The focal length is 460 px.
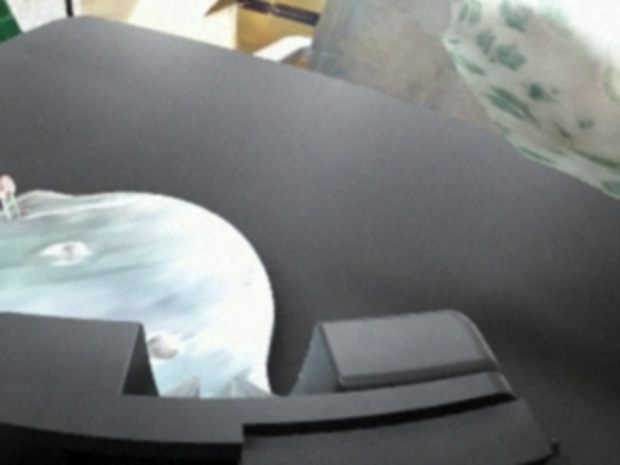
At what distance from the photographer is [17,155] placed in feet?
0.913

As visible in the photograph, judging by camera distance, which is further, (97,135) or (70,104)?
(70,104)

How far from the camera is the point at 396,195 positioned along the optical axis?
301 millimetres

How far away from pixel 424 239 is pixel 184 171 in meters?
0.158

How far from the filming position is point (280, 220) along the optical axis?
0.272m

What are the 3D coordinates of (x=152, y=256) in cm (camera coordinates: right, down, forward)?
(-7.4, 1.2, 21.1)

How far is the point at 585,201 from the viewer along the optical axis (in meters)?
0.322

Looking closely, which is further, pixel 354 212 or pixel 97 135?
pixel 97 135

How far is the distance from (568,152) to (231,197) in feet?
0.701

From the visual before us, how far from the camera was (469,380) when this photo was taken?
1.76 inches

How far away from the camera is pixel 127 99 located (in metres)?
0.348

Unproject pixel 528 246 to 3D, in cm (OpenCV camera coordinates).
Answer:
(14.1, 1.4, 28.0)

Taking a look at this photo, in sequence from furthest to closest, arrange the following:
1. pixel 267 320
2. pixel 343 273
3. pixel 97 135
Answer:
1. pixel 97 135
2. pixel 343 273
3. pixel 267 320

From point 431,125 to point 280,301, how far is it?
216 mm

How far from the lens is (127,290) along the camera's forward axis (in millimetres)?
195

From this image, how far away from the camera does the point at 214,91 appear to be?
0.370m

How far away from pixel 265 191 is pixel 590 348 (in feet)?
0.717
